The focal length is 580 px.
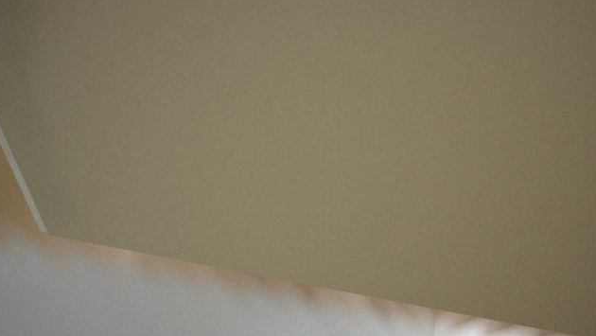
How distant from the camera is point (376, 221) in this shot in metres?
2.799

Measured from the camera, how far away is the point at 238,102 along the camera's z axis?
2.603 m

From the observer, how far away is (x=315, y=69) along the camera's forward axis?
238.5cm

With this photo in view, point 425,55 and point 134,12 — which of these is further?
point 134,12

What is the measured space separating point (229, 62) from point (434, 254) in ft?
4.355

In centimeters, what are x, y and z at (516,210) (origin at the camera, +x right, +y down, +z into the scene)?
(94.2, 18.4, 252.6)

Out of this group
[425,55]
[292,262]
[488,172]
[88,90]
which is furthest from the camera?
[292,262]

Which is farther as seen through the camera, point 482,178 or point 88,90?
point 88,90

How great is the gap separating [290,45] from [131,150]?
111.4cm

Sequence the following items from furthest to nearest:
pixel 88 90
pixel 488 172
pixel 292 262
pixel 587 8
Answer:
pixel 292 262
pixel 88 90
pixel 488 172
pixel 587 8

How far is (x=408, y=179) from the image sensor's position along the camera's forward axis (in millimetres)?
2592

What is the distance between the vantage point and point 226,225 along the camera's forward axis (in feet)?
10.288

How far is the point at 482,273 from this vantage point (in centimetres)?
280.7

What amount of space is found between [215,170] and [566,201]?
5.259 feet

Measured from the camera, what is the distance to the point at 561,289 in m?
2.726

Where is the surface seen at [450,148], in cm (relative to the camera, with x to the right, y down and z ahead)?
(63.4, -8.3, 242.8)

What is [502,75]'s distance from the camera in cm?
216.8

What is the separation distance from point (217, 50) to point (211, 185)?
0.780 meters

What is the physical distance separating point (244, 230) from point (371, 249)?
683mm

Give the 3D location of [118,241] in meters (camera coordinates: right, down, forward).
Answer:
(-1.077, 0.443, 3.510)

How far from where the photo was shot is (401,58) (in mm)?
2244

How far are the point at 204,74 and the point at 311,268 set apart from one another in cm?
121.7

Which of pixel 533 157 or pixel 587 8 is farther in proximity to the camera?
pixel 533 157
